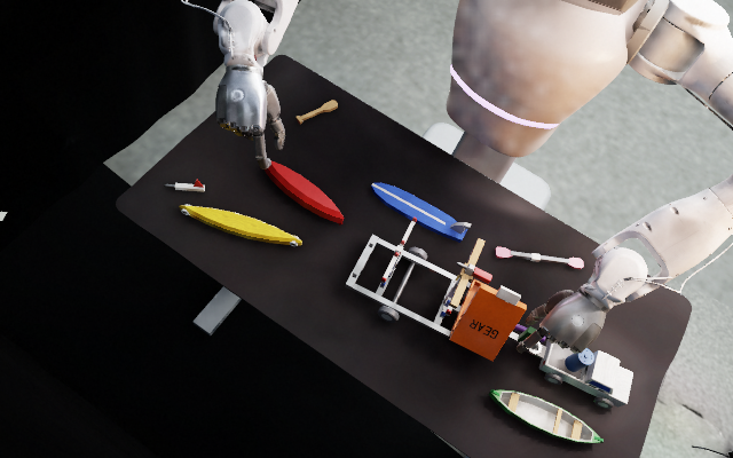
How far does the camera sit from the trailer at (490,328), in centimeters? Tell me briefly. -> It's 106.3 cm away.
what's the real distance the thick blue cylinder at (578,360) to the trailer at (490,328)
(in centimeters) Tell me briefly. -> I'd say 19.3 cm.
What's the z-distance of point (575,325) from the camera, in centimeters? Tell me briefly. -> I'd say 100.2 cm.
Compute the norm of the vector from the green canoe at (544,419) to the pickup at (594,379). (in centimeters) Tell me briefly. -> Somewhere around 12.7 cm.
